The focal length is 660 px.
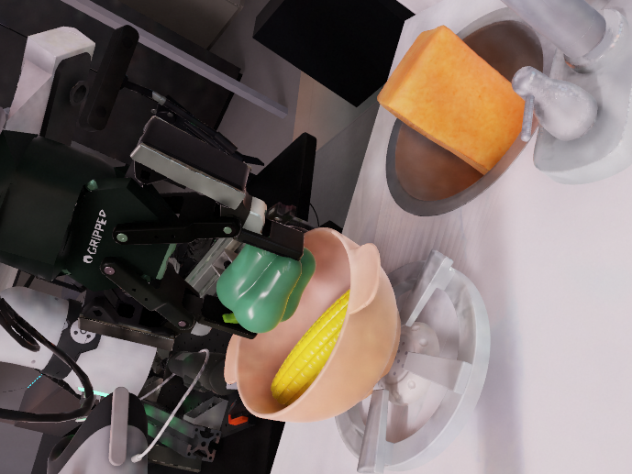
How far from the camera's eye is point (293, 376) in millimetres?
399

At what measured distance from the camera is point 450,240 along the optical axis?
42.8cm

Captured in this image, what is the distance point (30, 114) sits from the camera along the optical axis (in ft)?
1.28

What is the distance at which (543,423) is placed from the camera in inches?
12.53

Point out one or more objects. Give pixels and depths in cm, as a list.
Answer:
- green toy pepper [243,288]: 38.2 cm
- tap spout [586,27]: 25.6 cm
- tap knob [573,111]: 33.3 cm

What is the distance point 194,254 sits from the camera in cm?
114.9

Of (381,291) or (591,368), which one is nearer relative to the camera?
(591,368)

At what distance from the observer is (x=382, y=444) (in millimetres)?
378

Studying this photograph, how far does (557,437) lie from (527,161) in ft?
0.55

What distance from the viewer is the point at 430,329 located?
40.8 cm

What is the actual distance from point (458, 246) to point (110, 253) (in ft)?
0.69

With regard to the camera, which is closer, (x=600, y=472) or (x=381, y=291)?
(x=600, y=472)

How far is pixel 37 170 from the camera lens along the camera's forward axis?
33.8 centimetres

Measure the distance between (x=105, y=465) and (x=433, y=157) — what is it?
0.56m

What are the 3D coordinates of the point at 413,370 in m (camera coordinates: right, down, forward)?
(0.055, 0.076, 0.376)

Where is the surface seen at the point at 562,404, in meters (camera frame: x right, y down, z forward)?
(0.118, 0.080, 0.313)

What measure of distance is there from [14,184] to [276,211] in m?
0.57
